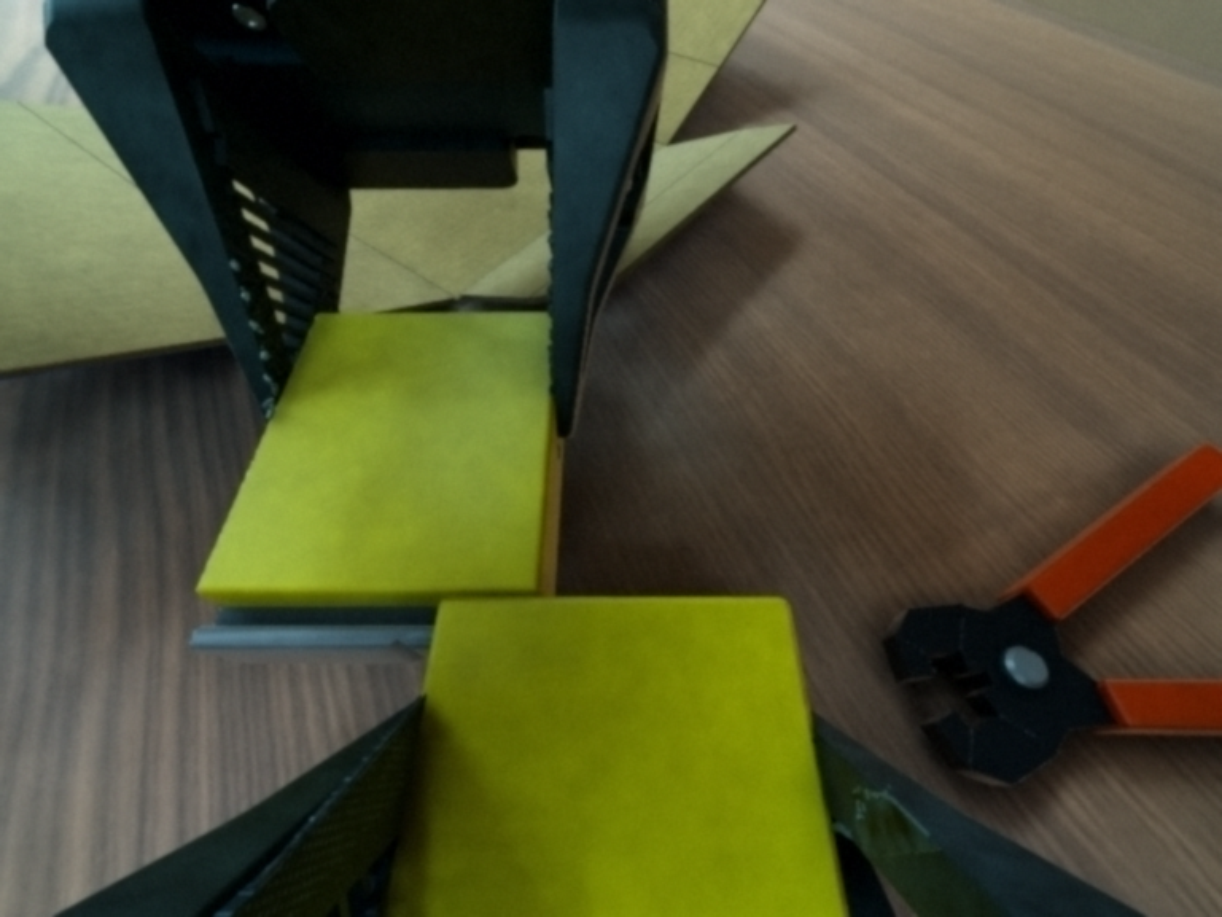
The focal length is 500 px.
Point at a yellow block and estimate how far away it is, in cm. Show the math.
Location: (350, 487)
Opposite edges: (240, 487), (561, 487)
Size in pixels = 561 - 240 = 321 px
Actual size: about 6.3 cm
Depth = focal length * actual size / size in pixels = 500 * 6.3 / 321 = 9.8 cm
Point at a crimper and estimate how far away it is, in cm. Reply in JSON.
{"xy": [982, 643], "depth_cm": 12.0}
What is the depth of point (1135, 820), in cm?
11.0
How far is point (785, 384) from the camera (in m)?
0.178
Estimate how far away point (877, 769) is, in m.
0.065
